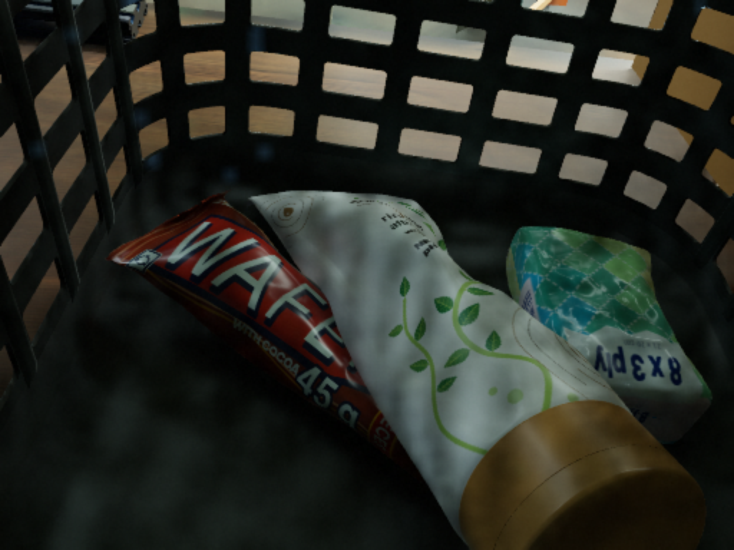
Tell me which of the red packet at pixel (270, 325) and the white tube bottle at pixel (488, 373) is more distant from the lens. Tell me briefly.
That's the red packet.
does pixel (526, 530) sit closer to the lens than pixel (509, 343) does
yes
For this image, determine the depth of pixel (479, 254). No need to be exact. Tell me briefly.
Somewhere near 31 cm.
I need the depth offset of pixel (181, 328) relative to pixel (548, 503), please. No need to be exact. Tell me briefly.
11 cm.
Is it pixel (423, 391) or pixel (179, 280) that's farther from the camera? Tell me briefly.
Farther: pixel (179, 280)
What distance separates the red packet at pixel (270, 325) from the white tube bottle at pixel (488, 373)? No need to be exact. Tell me briefly.
About 8 cm.
Using depth, how far is pixel (526, 530) from pixel (479, 254)? No need to be exact. Tell me briefly.
About 18 cm, straight-line.
